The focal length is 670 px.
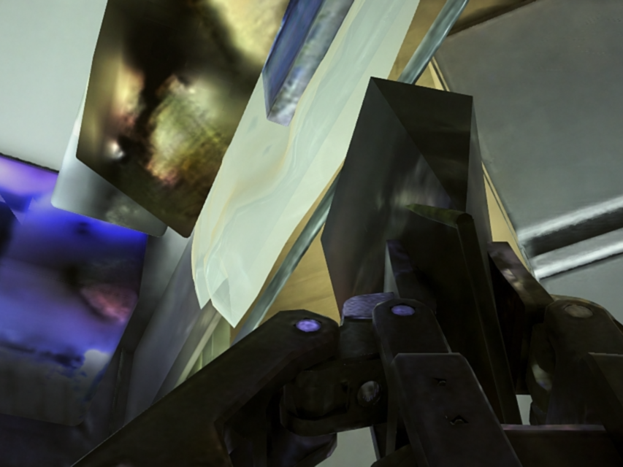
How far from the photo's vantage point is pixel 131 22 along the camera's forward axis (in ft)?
1.22

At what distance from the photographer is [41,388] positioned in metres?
0.56

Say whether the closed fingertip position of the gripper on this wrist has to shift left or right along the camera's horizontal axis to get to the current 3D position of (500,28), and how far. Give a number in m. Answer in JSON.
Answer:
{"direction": "right", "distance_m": 0.132}

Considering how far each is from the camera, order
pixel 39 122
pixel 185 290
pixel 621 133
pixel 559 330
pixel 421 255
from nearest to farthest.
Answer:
pixel 559 330 → pixel 421 255 → pixel 621 133 → pixel 39 122 → pixel 185 290

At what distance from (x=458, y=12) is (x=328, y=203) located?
10.1 centimetres

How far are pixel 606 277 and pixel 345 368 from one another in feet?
0.99

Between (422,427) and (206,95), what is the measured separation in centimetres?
34.2

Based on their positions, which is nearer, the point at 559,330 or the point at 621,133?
the point at 559,330

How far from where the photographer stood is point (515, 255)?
0.524 ft

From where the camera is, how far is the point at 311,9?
0.34 m

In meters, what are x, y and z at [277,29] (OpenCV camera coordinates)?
(-0.020, -0.117, 0.384)

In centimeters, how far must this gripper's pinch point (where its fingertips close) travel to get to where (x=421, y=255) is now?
2.3

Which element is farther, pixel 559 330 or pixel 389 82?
pixel 389 82

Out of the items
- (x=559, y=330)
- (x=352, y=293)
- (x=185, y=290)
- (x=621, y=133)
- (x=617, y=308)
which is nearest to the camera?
(x=559, y=330)

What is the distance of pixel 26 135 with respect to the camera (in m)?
0.54

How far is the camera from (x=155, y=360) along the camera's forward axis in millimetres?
610

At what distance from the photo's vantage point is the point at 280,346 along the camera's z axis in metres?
0.12

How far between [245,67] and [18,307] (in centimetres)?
25.5

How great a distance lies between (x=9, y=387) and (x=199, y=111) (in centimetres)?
30.8

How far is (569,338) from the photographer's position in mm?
117

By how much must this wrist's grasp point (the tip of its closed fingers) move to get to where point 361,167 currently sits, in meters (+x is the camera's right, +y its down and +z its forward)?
(-0.018, -0.033, 0.045)

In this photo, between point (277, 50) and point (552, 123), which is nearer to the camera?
point (277, 50)

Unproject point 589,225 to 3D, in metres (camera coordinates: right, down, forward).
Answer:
(0.174, -0.005, 0.422)

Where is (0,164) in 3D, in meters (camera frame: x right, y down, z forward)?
(-0.250, -0.056, 0.536)

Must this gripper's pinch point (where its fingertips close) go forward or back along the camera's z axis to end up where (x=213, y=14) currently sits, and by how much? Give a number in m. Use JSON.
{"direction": "forward", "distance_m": 0.198}

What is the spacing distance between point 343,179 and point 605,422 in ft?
0.51

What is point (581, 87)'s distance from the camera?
0.49 metres
